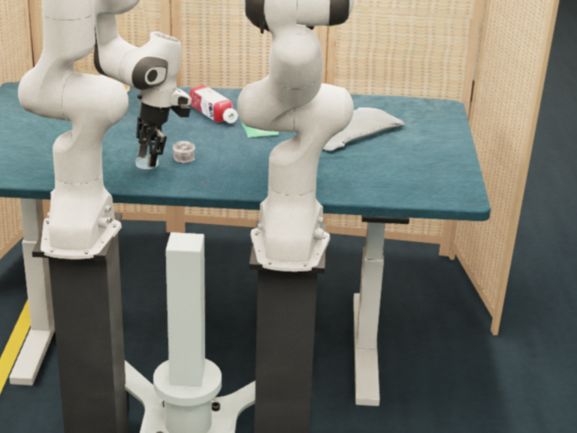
Q1. Of the two, the spot at x=167, y=48 and the spot at x=137, y=279, which is closest to the camera?
A1. spot at x=167, y=48

Q2. Distance, the spot at x=411, y=219 to the red juice bottle located at x=217, y=106? Report lengths in meters.
A2. 1.08

Q3. How much distance separates the camera from the red juice bottle located at x=217, y=106? Report lengths in meters.
A3. 3.05

Q4. Tell me the distance from the viewpoint to the spot at x=411, y=219. Report lengths in meters.
A4. 3.84

Q5. Could you estimate how far the spot at x=404, y=427 is from the camera? Report lengths in meters.
A5. 3.06

Q6. Compared with the spot at x=504, y=210, is the spot at x=145, y=145 farther from the camera? Yes or no?
A6. No.

Q7. How far away does the spot at x=451, y=363 sit from the point where this was shot? Report lengths in meters.
A7. 3.33

